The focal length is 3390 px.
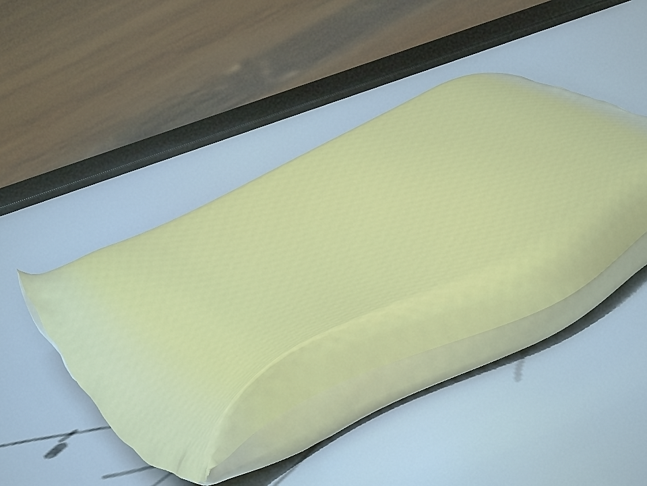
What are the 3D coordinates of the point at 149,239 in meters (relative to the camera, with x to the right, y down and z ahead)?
(-0.031, -0.001, 0.599)

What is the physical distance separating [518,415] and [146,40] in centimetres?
21.9

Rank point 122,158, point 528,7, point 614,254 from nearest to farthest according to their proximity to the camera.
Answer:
1. point 614,254
2. point 122,158
3. point 528,7

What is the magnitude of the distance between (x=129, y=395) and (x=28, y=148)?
0.16m

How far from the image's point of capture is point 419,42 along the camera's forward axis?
2.329ft

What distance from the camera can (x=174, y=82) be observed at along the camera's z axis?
722 mm

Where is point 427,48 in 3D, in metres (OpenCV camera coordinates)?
(0.021, -0.039, 0.680)

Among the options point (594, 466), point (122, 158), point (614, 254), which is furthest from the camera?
point (122, 158)

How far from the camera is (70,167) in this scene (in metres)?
0.67

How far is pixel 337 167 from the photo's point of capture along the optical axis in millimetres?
603

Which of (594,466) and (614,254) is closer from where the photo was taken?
(594,466)

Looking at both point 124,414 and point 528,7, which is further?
point 528,7

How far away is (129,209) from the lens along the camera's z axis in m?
0.65

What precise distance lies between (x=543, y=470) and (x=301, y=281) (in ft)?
0.20

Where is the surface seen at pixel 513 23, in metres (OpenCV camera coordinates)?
(0.038, -0.044, 0.680)

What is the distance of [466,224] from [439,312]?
0.075ft

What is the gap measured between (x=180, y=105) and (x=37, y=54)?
5.5cm

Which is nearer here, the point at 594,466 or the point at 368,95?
the point at 594,466

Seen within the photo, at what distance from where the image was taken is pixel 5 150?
712mm

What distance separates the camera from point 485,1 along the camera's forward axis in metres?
0.72

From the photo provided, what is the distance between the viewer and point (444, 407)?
1.832 feet

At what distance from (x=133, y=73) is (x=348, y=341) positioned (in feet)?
0.62

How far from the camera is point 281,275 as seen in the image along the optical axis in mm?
575
